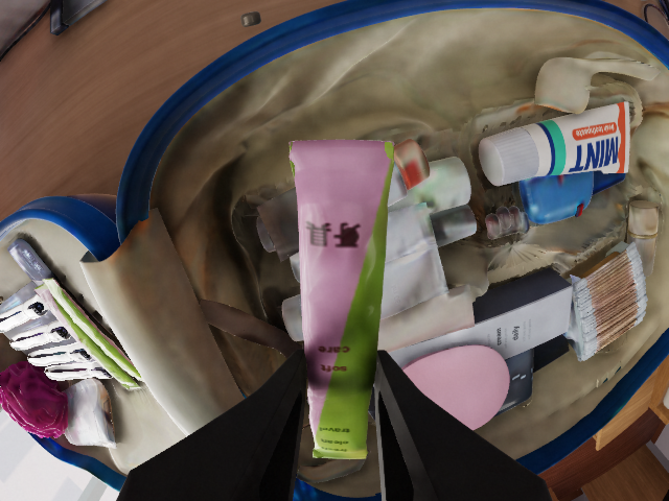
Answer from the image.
**Question:** Compute the depth of the white toothpaste tube seen at column 571, row 145 in camera coordinates. I need it in centimeters. Roughly is fine. Write numbers in words.
**Answer:** Sixteen centimetres

**Question:** Find the distance between the beige tube seen at column 455, row 308 and the camera. I need it in centimeters. Roughly is fine. Write numbers in words.
**Answer:** Nineteen centimetres

**Question:** Distance of the white toothpaste tube seen at column 571, row 145 relative to the beige tube seen at column 455, row 308? I need it in centimeters. Roughly is fine. Write numbers in words.
**Answer:** Fourteen centimetres

**Question:** When you look at this picture and think about how far things are from the camera, which would you say is nearer, the surface at column 81, row 412 or the surface at column 429, row 108?
**Answer:** The surface at column 429, row 108

**Question:** The surface at column 275, row 165 to the cotton swab pack seen at column 608, row 292, how far? I need it in centimeters. Roughly is fine. Write numbers in words.
**Answer:** Twenty-seven centimetres

**Question:** What depth would a depth sensor at the camera report for the cotton swab pack seen at column 608, row 292? I need it in centimeters. Roughly is fine. Write numbers in words.
**Answer:** Eighteen centimetres

